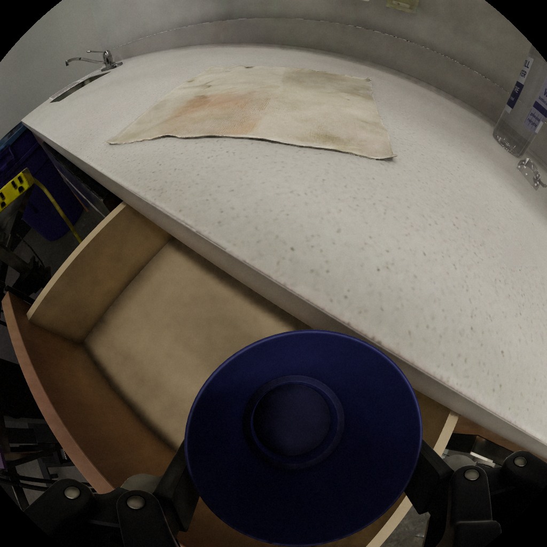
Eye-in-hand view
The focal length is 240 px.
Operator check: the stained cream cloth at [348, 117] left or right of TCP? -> Right for the stained cream cloth at [348, 117].
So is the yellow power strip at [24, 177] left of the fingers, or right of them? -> Easy: left.
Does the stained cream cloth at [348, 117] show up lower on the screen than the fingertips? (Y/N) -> N.
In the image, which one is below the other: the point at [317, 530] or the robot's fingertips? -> In the image, the point at [317, 530] is below the robot's fingertips.
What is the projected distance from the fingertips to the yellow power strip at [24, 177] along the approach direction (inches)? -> 3.2 inches from the fingertips.
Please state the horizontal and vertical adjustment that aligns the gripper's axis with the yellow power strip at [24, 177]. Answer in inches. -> The sideways and vertical offset from the gripper's axis to the yellow power strip at [24, 177] is 13.6 inches left and 8.0 inches up.
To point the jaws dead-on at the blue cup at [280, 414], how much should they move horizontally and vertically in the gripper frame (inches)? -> The alignment correction needed for the blue cup at [280, 414] in the gripper's frame is 0.3 inches left and 0.4 inches down.
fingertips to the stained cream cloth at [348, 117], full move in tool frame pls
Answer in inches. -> Move the gripper 2.6 inches right, 9.4 inches up and 4.3 inches forward.
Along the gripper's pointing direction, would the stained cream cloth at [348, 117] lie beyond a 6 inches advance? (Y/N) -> N
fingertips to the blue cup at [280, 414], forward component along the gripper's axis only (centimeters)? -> 3.9 centimeters more.
